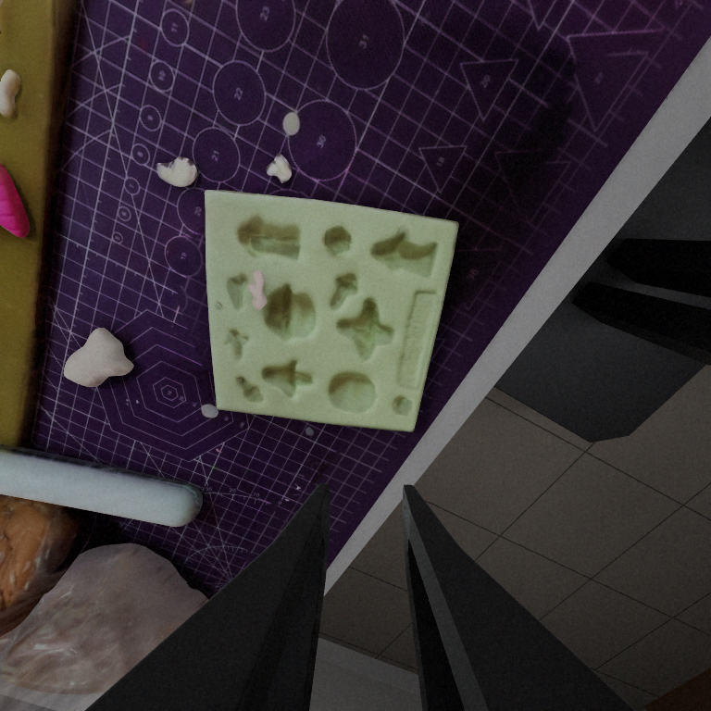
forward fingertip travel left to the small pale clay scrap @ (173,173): 3 inches.
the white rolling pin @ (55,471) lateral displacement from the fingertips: 7 inches left.
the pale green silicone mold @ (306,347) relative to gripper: 1 inch left, then 1 inch up, then 3 inches forward.
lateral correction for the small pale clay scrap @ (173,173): 3 inches left.
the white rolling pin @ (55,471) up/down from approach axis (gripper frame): The gripper's vertical error to the white rolling pin @ (55,471), expressed in its own frame, is 2 inches down.
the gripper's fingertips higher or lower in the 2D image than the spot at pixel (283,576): Higher.
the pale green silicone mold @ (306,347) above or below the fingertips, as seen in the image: Above.
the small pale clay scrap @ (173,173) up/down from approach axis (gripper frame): For the arm to point straight at the small pale clay scrap @ (173,173), its up/down shift in gripper coordinates is 4 inches up.
